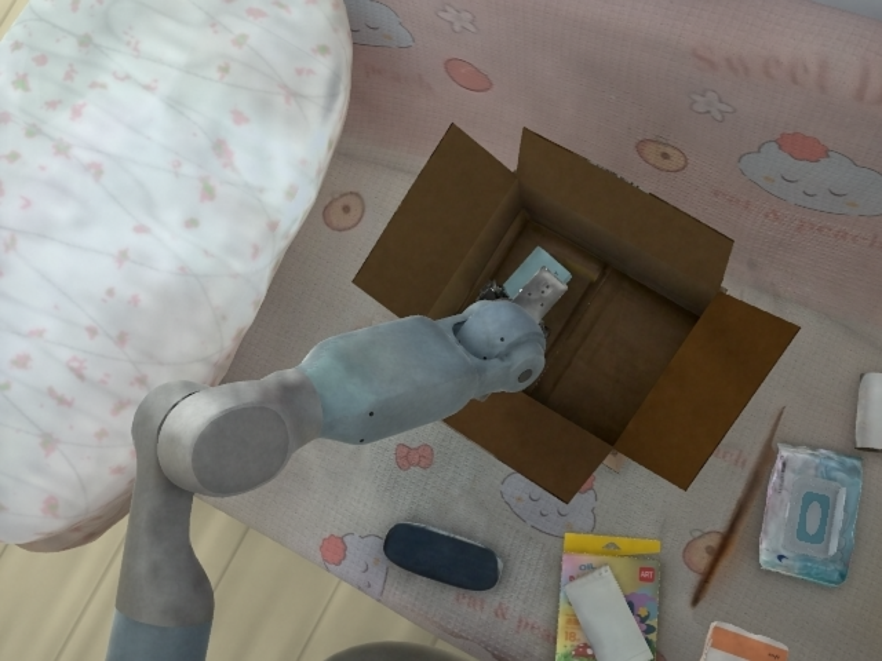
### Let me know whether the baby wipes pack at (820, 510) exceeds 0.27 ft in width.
yes

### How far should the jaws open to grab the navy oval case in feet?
0.2

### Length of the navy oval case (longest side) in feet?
0.5

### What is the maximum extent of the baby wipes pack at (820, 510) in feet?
0.6

